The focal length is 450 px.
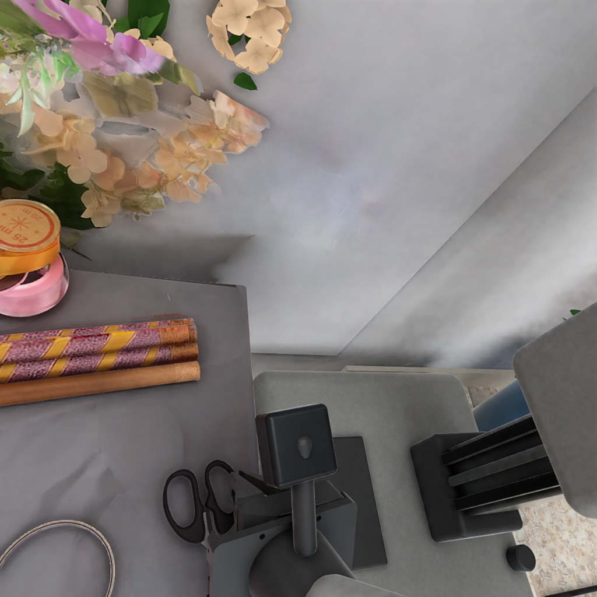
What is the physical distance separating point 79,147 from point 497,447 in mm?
643

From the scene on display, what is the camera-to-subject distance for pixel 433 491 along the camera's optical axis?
74.8 centimetres

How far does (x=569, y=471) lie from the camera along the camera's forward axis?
40.5 cm

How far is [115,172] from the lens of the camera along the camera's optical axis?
0.419 metres

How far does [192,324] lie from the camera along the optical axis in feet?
1.445

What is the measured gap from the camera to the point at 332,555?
0.880 feet

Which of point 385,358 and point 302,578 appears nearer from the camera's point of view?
point 302,578

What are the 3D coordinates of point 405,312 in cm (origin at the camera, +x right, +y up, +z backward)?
(19.5, -2.5, -81.9)

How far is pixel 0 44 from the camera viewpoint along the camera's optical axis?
9.95 inches

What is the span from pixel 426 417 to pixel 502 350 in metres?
0.307

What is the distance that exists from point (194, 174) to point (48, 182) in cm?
14.4

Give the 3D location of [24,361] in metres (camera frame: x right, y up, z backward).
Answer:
(-0.232, -0.054, -0.380)

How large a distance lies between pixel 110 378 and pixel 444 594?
639mm

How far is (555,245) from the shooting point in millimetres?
693

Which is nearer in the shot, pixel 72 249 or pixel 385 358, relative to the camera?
pixel 72 249

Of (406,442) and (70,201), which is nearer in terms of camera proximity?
(70,201)

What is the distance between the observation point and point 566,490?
1.335 feet
